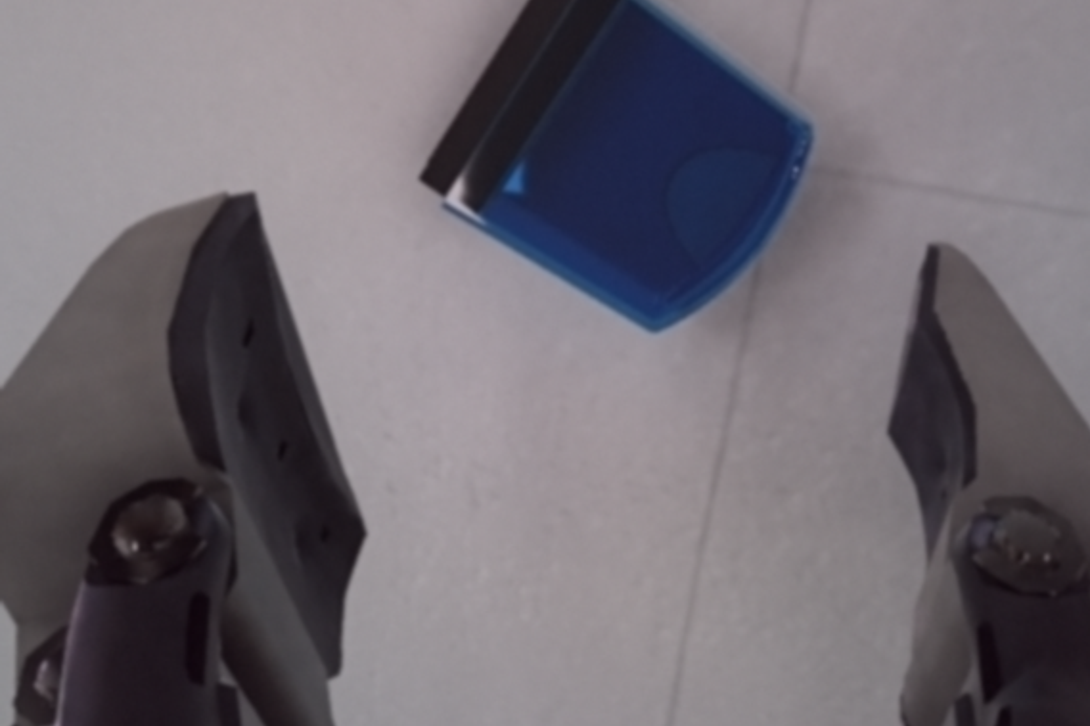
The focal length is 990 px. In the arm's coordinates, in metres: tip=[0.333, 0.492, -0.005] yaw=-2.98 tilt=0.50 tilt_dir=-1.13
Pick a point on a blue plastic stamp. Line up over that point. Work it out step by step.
Blue plastic stamp: pixel (594, 148)
Where the gripper would land: (644, 191)
Offset right in the picture ≈ -0.008 m
Offset up in the picture ≈ 0.007 m
Picture right, in the arm's axes = (cos(yaw), sin(yaw)) = (cos(-2.98), sin(-2.98)) = (-0.987, -0.161)
Picture up, in the arm's axes = (-sin(yaw), cos(yaw)) = (0.161, -0.987)
Move = offset right × picture right + offset up × picture up = -0.008 × (-0.987, -0.161) + 0.007 × (0.161, -0.987) = (0.009, -0.006) m
New position = tip + move = (0.333, 0.492) + (0.009, -0.006) = (0.342, 0.486) m
Length of the move = √(0.009² + (-0.006)²) = 0.011 m
Already lined up (within 0.02 m)? 0.011 < 0.02, so yes
